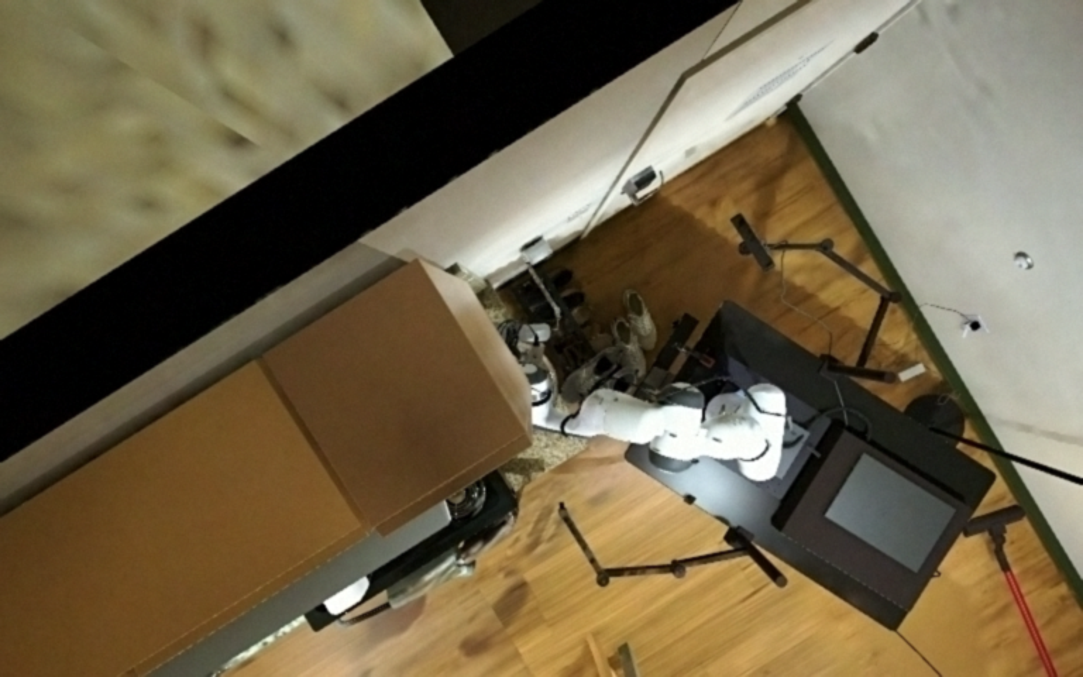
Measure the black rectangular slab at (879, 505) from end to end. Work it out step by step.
True size ≈ 34.5 cm
Endpoints: (841, 482), (936, 541)
Size in pixels = √((936 − 841)² + (541 − 482)²) = 112 px
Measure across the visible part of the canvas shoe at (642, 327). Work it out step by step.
True size ≈ 27.4 cm
Endpoints: (630, 289), (650, 349)
Size in pixels = √((650 − 630)² + (349 − 289)²) = 63 px
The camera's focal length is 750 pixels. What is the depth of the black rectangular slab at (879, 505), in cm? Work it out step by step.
Distance from the camera = focal length × true size ÷ size in pixels = 750 × 34.5 ÷ 112 = 231.0 cm
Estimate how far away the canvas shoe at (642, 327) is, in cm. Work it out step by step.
Distance from the camera = focal length × true size ÷ size in pixels = 750 × 27.4 ÷ 63 = 326.2 cm
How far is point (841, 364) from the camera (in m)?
2.306
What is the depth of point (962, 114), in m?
2.236
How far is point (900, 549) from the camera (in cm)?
230.5
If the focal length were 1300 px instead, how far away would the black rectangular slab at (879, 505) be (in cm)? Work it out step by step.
Distance from the camera = focal length × true size ÷ size in pixels = 1300 × 34.5 ÷ 112 = 400.4 cm
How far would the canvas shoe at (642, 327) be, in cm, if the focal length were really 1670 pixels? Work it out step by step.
Distance from the camera = focal length × true size ÷ size in pixels = 1670 × 27.4 ÷ 63 = 726.3 cm
